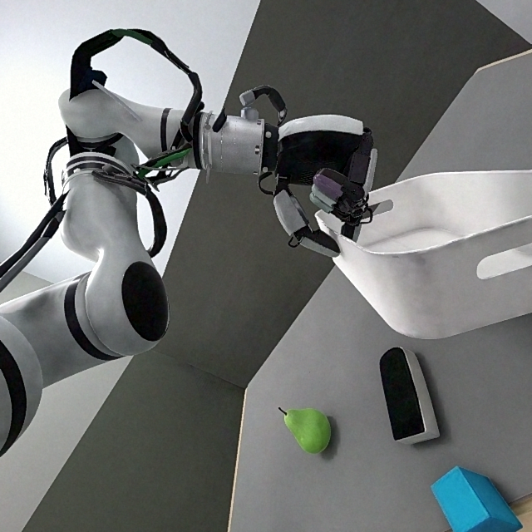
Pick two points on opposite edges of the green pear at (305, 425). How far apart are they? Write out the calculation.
Real size ≈ 6.6 cm
Endpoints: (293, 433), (323, 414)
Size in pixels = √((323 − 293)² + (433 − 414)²) = 36 px
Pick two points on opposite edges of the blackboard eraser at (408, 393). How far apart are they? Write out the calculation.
Real size ≈ 5.7 cm
Endpoints: (385, 399), (427, 389)
Size in pixels = √((427 − 385)² + (399 − 389)²) = 43 px
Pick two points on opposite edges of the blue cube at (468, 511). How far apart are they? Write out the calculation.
Real size ≈ 5.6 cm
Endpoints: (450, 525), (497, 490)
Size in pixels = √((497 − 450)² + (525 − 490)²) = 59 px
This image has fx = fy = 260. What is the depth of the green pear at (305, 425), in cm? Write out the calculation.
Depth = focal length × real size / size in pixels = 260 × 6.6 / 36 = 47.7 cm
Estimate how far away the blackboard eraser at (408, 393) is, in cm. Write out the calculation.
Depth = focal length × real size / size in pixels = 260 × 5.7 / 43 = 34.5 cm
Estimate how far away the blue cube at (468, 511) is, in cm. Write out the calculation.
Depth = focal length × real size / size in pixels = 260 × 5.6 / 59 = 24.7 cm
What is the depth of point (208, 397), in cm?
129.9
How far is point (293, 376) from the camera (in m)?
0.72
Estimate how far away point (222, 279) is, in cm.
104.1
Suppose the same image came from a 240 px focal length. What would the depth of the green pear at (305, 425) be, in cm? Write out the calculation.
Depth = focal length × real size / size in pixels = 240 × 6.6 / 36 = 44.0 cm
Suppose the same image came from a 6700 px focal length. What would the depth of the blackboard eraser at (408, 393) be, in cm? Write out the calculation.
Depth = focal length × real size / size in pixels = 6700 × 5.7 / 43 = 888.1 cm
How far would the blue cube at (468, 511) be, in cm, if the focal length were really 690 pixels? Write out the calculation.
Depth = focal length × real size / size in pixels = 690 × 5.6 / 59 = 65.5 cm
